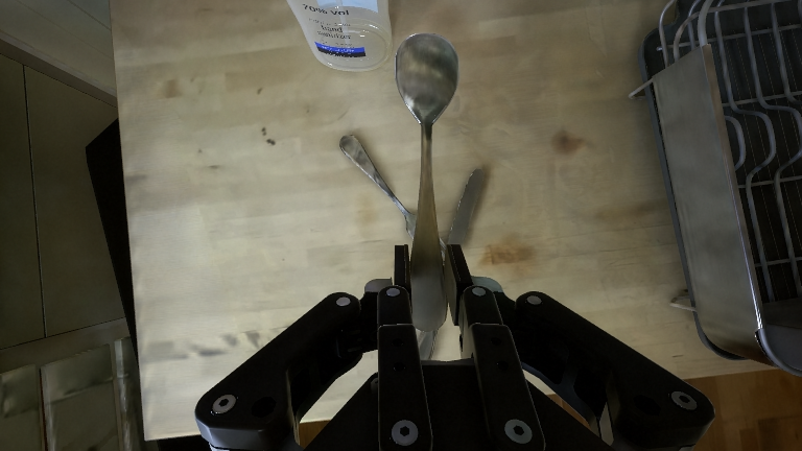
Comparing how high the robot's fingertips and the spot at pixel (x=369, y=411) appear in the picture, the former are higher.
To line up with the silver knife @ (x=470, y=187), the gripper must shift right.
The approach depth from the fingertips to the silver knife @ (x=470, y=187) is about 25.0 centimetres.
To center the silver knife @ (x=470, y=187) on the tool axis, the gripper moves 7.1 centimetres right and 4.8 centimetres down.
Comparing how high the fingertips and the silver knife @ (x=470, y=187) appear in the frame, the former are lower.
